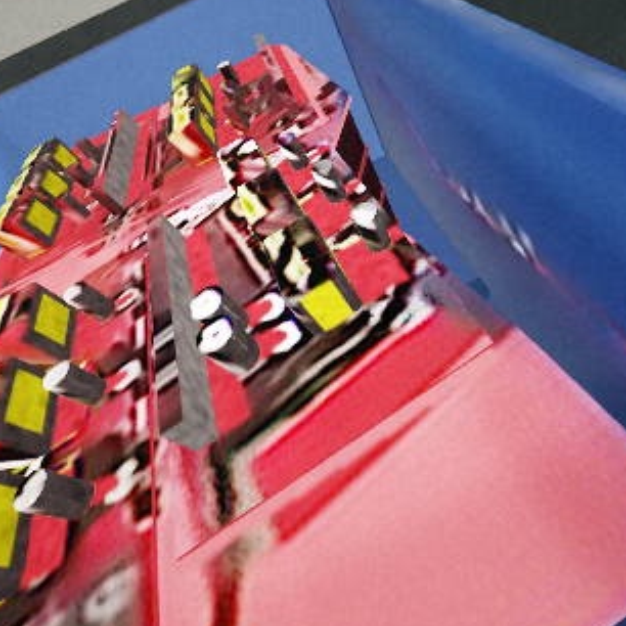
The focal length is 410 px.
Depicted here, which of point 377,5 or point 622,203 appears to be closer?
point 622,203

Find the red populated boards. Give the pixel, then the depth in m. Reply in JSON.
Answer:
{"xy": [518, 539], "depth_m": 0.124}

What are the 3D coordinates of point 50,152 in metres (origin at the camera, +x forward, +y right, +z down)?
(0.344, -0.216, -0.143)

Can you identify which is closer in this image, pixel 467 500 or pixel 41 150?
pixel 467 500

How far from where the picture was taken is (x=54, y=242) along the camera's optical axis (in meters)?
0.315

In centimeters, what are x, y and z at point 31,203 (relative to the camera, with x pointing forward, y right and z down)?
(30.6, -19.6, -8.7)

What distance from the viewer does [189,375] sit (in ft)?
0.586

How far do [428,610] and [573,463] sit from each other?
0.054 metres

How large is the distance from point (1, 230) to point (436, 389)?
0.979ft

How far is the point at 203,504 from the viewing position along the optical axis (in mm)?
169

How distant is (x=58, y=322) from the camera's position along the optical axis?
0.787 feet

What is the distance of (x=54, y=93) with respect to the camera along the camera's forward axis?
0.370 m

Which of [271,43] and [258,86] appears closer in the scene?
[258,86]

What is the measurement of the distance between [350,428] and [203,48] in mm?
379

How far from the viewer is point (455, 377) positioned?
5.83 inches

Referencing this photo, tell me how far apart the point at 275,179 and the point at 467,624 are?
6.62 inches

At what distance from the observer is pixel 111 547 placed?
178 millimetres

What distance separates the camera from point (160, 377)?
0.174 m
